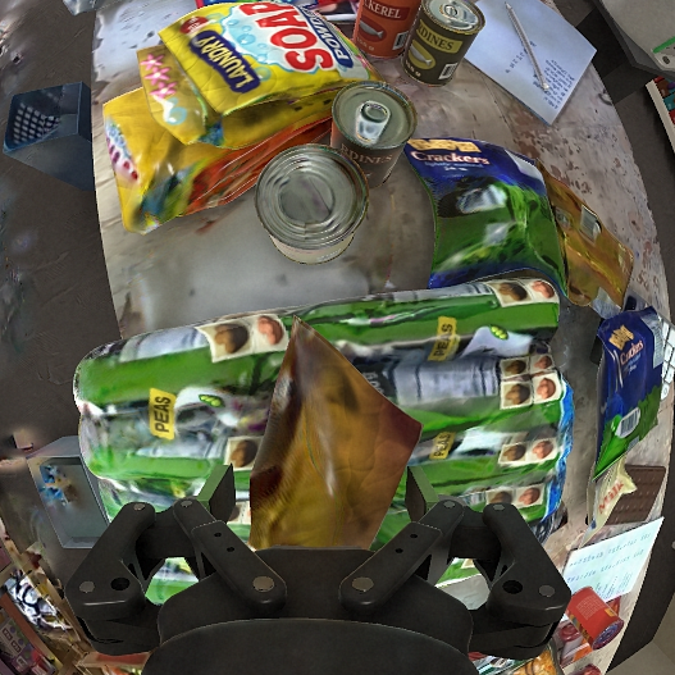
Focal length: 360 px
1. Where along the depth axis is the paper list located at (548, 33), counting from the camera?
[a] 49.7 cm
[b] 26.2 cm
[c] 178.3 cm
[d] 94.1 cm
b
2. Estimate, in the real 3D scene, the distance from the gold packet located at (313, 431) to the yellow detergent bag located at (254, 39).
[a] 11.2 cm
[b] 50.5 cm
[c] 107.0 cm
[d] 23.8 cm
d
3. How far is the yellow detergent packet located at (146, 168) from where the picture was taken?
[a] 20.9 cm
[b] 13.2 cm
a
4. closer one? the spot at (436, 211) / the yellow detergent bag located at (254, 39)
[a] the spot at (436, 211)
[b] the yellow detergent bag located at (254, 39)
b
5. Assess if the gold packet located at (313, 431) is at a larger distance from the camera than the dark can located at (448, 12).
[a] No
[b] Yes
a
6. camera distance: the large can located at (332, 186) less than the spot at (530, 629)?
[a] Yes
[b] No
b
